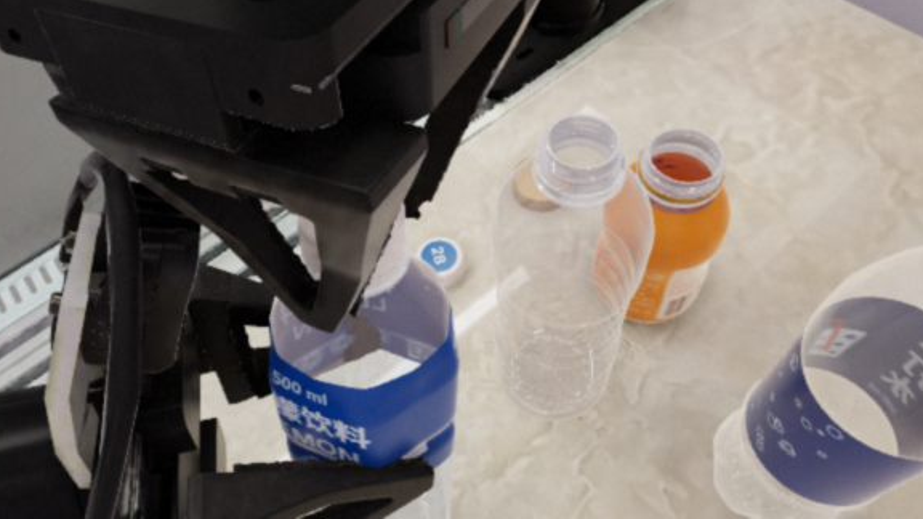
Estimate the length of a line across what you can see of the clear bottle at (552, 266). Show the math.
Actual size ~ 5.9 cm
Edge pixels: (491, 266), (645, 266)
Apparent size = 645 - 491 = 154 px
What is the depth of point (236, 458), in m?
0.383
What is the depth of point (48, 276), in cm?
47.4
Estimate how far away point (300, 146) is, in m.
0.112
